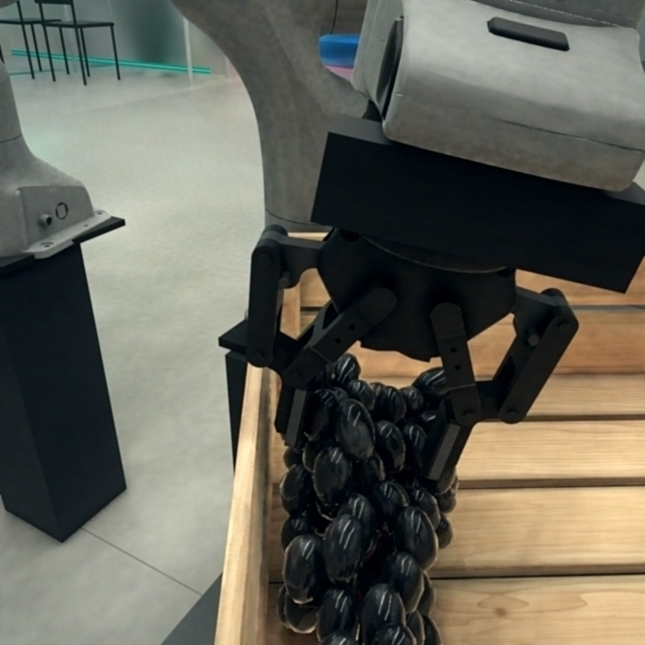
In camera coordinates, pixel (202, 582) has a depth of 920 mm.
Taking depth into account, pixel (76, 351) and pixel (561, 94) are 874 mm apart.
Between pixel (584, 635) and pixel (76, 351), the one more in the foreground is pixel (584, 635).
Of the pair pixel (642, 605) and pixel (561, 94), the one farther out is pixel (642, 605).
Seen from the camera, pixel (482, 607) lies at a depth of 346 mm.
